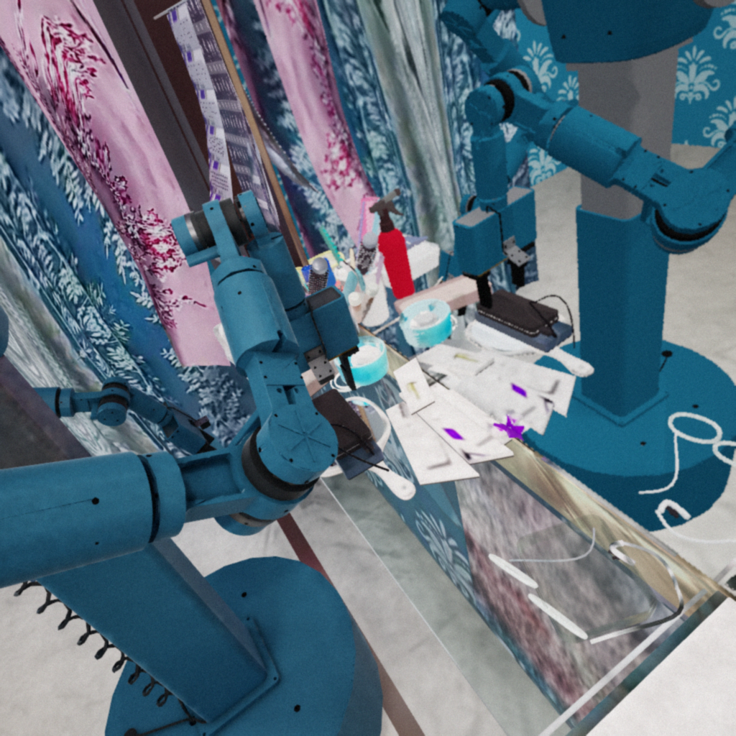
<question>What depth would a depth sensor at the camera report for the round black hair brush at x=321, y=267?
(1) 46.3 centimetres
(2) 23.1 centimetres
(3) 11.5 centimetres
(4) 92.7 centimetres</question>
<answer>(4) 92.7 centimetres</answer>
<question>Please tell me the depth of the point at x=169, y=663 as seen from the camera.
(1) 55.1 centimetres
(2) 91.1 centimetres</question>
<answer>(2) 91.1 centimetres</answer>
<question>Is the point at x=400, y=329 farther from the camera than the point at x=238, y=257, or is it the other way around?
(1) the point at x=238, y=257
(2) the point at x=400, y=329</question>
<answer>(2) the point at x=400, y=329</answer>
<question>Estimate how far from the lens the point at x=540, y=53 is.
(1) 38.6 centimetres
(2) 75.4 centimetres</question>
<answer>(1) 38.6 centimetres</answer>
